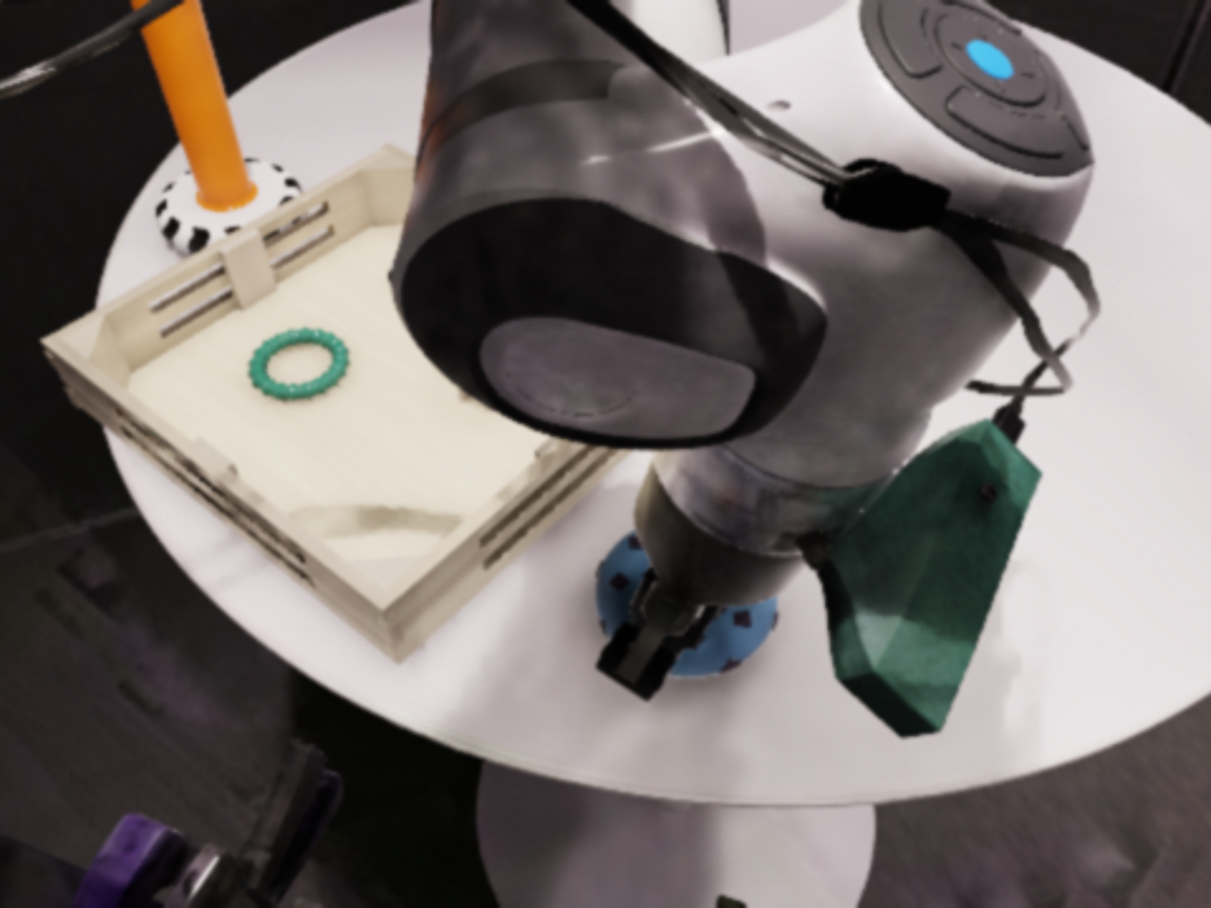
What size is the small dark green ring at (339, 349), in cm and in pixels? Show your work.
True size ≈ 6.5 cm
Edges: (247, 364), (350, 364)
Apparent size = 350 - 247 = 103 px
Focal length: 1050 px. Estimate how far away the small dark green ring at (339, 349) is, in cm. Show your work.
Distance from the camera = focal length × true size / apparent size = 1050 × 6.5 / 103 = 66.3 cm
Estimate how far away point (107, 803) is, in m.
1.598
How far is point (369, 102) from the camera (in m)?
0.911
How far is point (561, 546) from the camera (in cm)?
60.1
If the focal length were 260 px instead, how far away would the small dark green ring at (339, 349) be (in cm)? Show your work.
Distance from the camera = focal length × true size / apparent size = 260 × 6.5 / 103 = 16.4 cm
